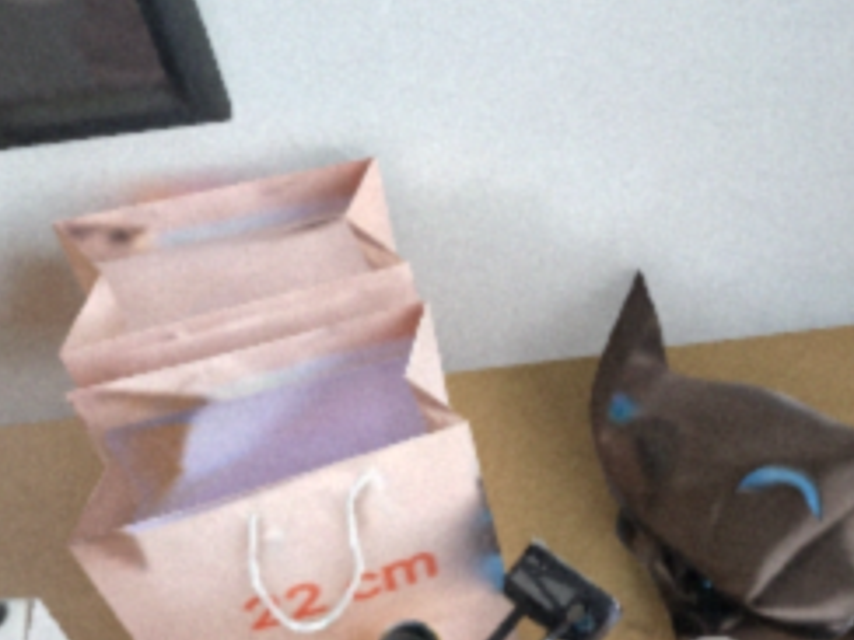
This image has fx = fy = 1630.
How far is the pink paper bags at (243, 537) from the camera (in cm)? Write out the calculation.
True span ≈ 23.4 cm
Endpoints: (91, 577), (482, 476)
Apparent span = √((482 - 91)² + (577 - 476)²) = 404 px
Distance = focal length · true span / apparent span = 1630 · 23.4 / 404 = 94.4 cm
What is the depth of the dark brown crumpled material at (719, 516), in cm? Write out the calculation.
True span ≈ 17.1 cm
Endpoints: (665, 604), (794, 399)
Apparent span = √((794 - 665)² + (604 - 399)²) = 242 px
Distance = focal length · true span / apparent span = 1630 · 17.1 / 242 = 115.2 cm
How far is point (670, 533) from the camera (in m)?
1.126
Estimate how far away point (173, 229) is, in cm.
104.0
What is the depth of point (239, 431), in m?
0.970
